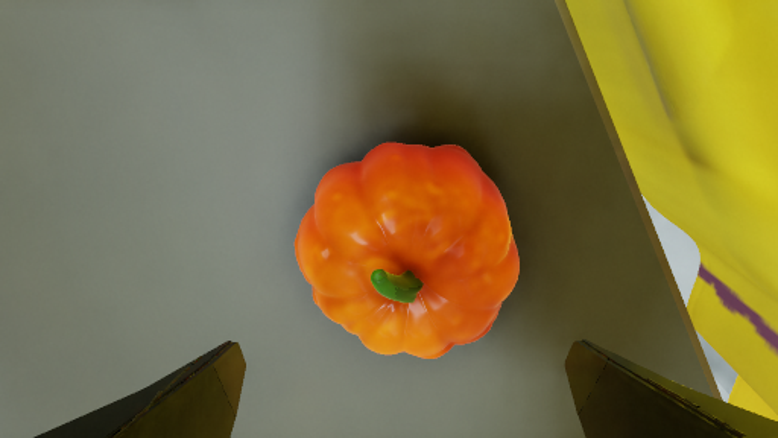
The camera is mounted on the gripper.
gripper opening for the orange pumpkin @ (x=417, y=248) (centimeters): 7.5
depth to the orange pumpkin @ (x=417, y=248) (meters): 0.165
